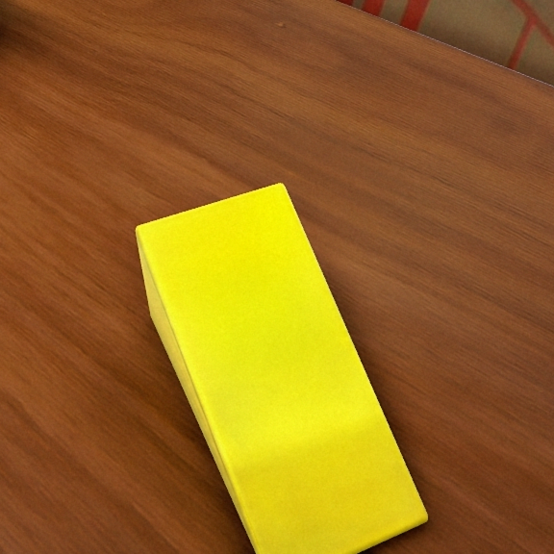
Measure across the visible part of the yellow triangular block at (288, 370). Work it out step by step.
Physical size ≈ 3.0 cm
Edges: (194, 412), (352, 343)
Size in pixels = sqrt((352 - 194)^2 + (412 - 343)^2) = 172 px
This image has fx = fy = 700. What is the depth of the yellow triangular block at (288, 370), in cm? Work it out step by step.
Distance from the camera = focal length * physical size / size in pixels = 700 * 3.0 / 172 = 12.2 cm
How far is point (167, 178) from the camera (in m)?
0.175
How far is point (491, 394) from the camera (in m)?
0.134
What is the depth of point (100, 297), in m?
0.150
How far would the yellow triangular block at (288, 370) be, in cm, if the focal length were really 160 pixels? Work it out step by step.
Distance from the camera = focal length * physical size / size in pixels = 160 * 3.0 / 172 = 2.8 cm
